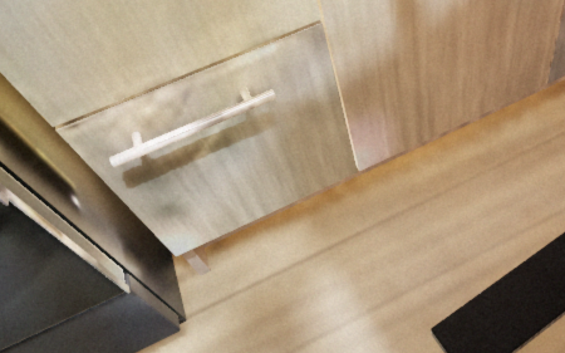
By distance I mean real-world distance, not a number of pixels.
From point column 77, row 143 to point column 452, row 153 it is 61 cm.
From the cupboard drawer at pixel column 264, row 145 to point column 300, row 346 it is 31 cm.
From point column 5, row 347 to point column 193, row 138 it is 31 cm.
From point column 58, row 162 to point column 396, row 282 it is 50 cm.
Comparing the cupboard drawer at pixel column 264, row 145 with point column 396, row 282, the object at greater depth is point column 396, row 282.
